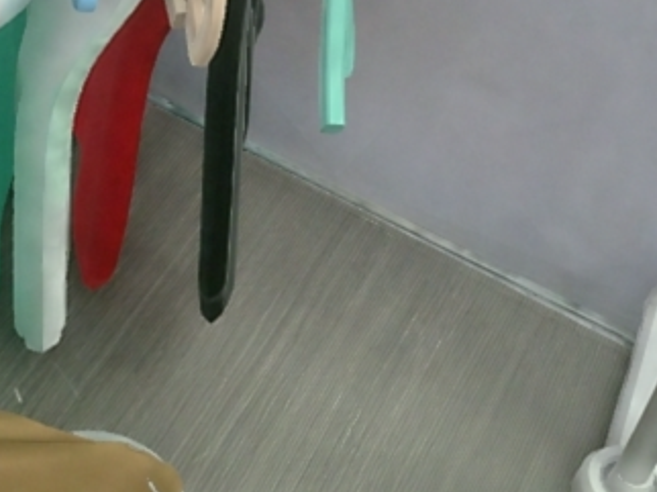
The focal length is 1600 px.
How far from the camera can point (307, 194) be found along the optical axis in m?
1.12

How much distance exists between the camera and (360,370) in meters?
1.03

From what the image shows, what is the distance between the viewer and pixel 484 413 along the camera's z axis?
1.03 metres

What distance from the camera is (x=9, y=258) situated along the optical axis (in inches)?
40.55

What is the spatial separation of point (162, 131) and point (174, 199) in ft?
0.21

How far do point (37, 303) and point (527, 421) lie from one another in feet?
1.08

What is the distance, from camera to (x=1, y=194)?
3.415 feet

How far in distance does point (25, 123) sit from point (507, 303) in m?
0.39

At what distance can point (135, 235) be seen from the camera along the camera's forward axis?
3.494ft

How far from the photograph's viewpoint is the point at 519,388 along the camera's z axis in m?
1.05

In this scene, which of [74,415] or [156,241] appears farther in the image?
[156,241]

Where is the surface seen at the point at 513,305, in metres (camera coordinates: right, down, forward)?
(0.126, 0.041, 1.097)

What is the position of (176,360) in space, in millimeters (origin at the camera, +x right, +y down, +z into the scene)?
(-95, 72, 1005)

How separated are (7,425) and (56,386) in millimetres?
178

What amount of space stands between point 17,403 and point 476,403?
0.955 ft

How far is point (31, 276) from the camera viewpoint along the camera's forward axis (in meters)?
0.90

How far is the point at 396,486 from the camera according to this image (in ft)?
3.21

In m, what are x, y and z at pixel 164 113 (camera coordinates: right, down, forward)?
(-0.117, -0.095, 1.146)

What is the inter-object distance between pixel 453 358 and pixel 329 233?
0.414ft
